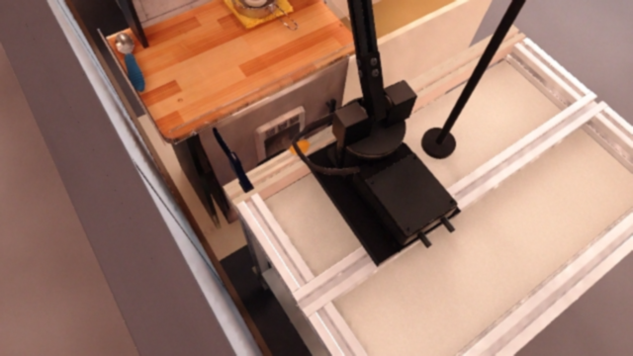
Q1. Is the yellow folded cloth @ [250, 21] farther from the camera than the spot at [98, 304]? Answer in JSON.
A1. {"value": false}

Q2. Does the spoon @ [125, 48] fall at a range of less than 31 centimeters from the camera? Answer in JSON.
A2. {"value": false}

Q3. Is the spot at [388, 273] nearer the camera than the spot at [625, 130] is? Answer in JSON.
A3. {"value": true}

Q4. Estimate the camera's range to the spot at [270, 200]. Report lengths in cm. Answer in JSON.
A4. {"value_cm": 67.5}

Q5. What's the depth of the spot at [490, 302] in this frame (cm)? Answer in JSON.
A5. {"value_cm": 61.7}

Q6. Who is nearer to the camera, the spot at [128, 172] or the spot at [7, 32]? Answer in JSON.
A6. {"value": "spot at [128, 172]"}

